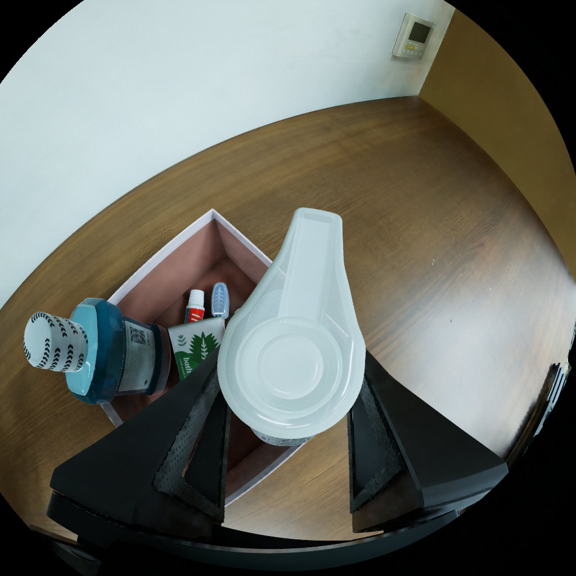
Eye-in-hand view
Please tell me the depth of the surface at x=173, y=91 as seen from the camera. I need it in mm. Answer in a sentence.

The surface at x=173, y=91 appears at a camera distance of 225 millimeters.

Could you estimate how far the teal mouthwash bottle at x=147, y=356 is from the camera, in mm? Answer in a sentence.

Relative to the camera, the teal mouthwash bottle at x=147, y=356 sits at a depth of 190 millimeters.

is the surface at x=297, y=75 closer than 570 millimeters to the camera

yep

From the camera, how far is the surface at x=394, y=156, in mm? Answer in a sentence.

Measured from the camera, the surface at x=394, y=156 is 383 millimeters away.

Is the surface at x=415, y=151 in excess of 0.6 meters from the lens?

nope

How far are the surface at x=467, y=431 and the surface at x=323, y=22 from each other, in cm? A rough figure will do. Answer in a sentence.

Measured point to point, the surface at x=467, y=431 and the surface at x=323, y=22 are 66 centimeters apart.

